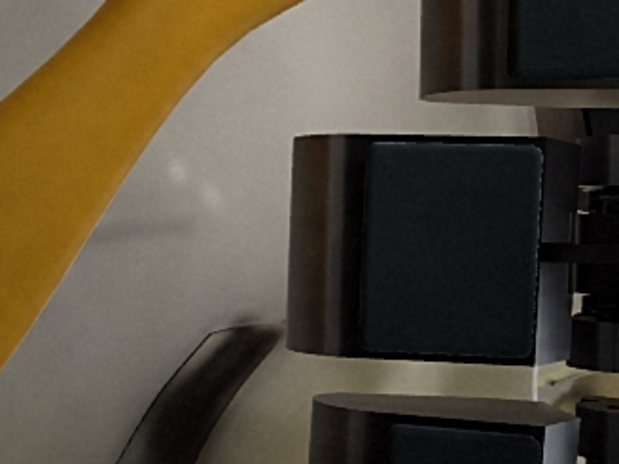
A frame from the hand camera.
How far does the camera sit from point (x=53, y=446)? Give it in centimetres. About 22.1 centimetres.
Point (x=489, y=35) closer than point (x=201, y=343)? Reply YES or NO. YES.
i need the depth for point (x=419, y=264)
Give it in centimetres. About 10.9 centimetres.
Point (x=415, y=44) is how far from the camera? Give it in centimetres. About 26.8 centimetres.
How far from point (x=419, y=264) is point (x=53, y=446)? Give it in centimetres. About 13.8 centimetres.
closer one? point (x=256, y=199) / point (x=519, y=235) Point (x=519, y=235).
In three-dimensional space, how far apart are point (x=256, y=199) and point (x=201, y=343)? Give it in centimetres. About 3.7 centimetres.
